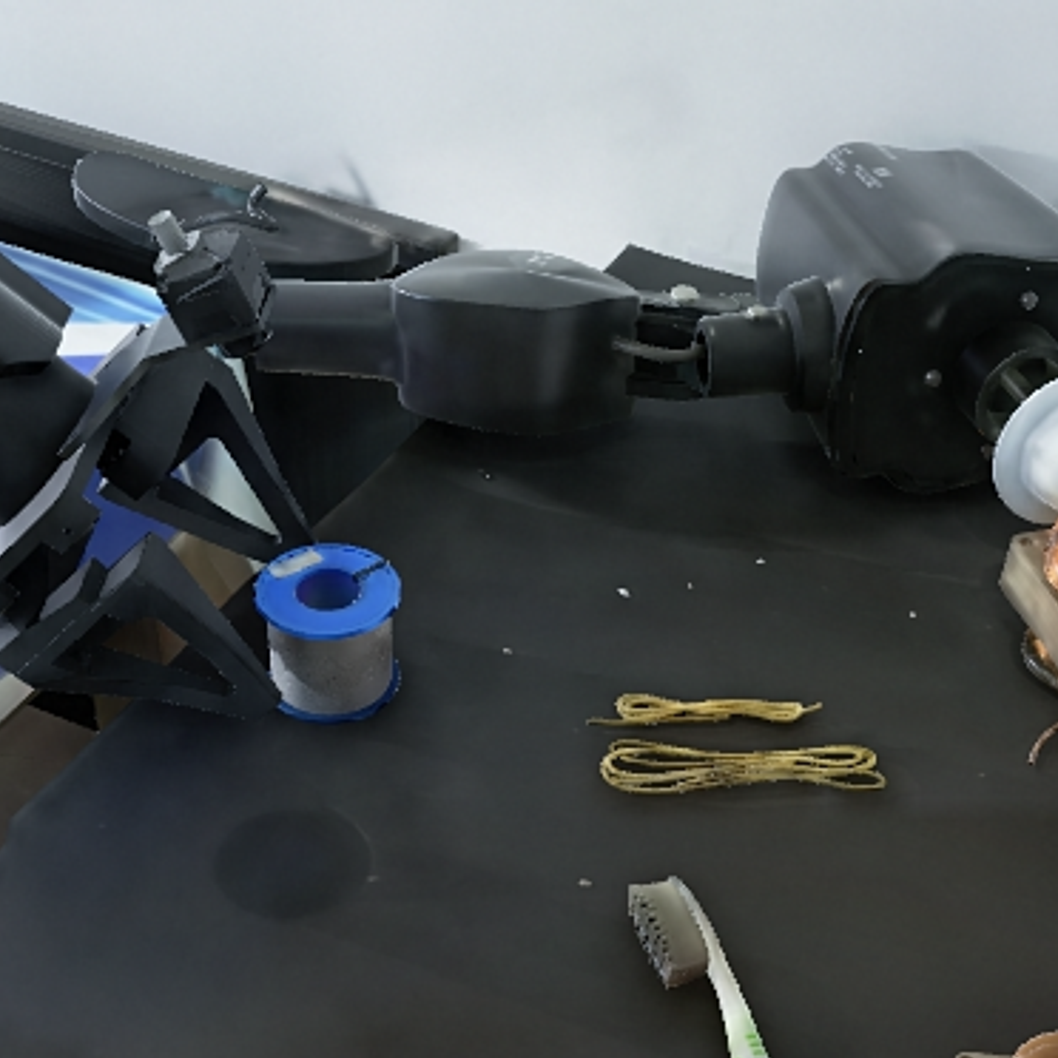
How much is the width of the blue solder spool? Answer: 4.1 cm
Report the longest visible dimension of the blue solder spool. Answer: 6.2 cm
